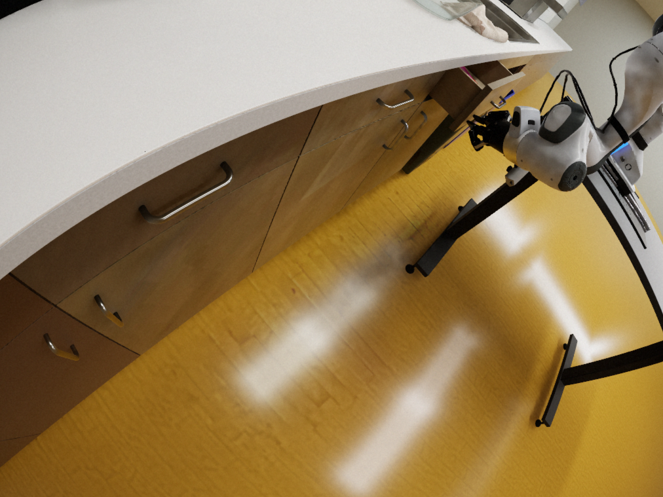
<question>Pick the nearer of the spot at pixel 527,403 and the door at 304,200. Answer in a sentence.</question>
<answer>The nearer to the camera, of the spot at pixel 527,403 and the door at 304,200, is the door at 304,200.</answer>
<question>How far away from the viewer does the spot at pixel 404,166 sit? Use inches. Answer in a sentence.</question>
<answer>From where the picture was taken, the spot at pixel 404,166 is about 61.7 in away.</answer>
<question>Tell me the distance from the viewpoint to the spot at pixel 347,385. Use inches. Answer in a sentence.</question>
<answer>The depth at the spot at pixel 347,385 is 41.2 in.</answer>
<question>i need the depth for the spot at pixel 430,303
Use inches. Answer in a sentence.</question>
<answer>The picture puts the spot at pixel 430,303 at a depth of 51.9 in.</answer>
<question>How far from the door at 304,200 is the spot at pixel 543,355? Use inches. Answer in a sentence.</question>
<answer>The distance of the spot at pixel 543,355 from the door at 304,200 is about 63.0 in.</answer>
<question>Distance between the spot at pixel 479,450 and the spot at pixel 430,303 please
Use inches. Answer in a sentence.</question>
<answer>The actual distance between the spot at pixel 479,450 and the spot at pixel 430,303 is close to 27.9 in.</answer>
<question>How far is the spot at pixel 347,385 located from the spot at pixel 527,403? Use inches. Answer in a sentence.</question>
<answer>The distance of the spot at pixel 347,385 from the spot at pixel 527,403 is about 39.9 in.</answer>
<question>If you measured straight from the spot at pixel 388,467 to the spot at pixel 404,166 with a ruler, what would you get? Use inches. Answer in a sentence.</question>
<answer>The estimated distance from the spot at pixel 404,166 to the spot at pixel 388,467 is 53.5 in.</answer>
